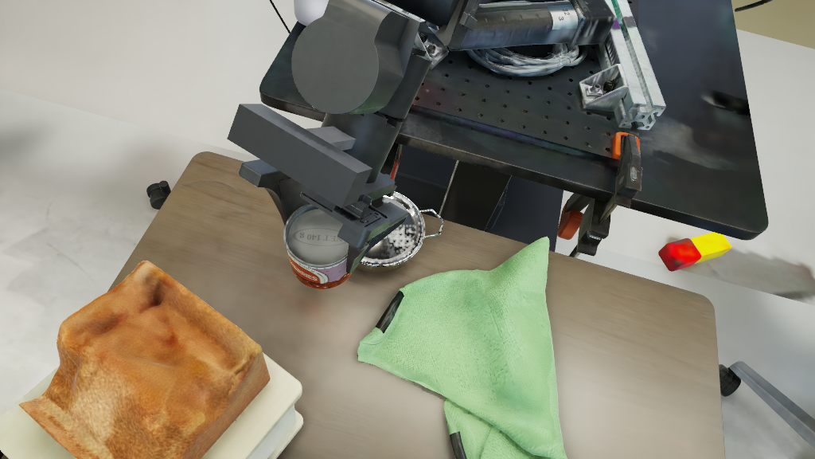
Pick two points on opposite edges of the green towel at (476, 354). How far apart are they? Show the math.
Physical size ≈ 18.4 cm
Opposite edges: (370, 363), (553, 348)
Apparent size = √((553 - 370)² + (363 - 348)²) = 184 px
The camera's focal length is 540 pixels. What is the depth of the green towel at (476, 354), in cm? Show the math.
Depth = focal length × physical size / apparent size = 540 × 18.4 / 184 = 54.0 cm
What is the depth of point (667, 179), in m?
0.620
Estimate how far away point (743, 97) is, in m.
0.719
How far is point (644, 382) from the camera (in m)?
0.555
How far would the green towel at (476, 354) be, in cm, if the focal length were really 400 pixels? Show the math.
Depth = focal length × physical size / apparent size = 400 × 18.4 / 184 = 40.0 cm
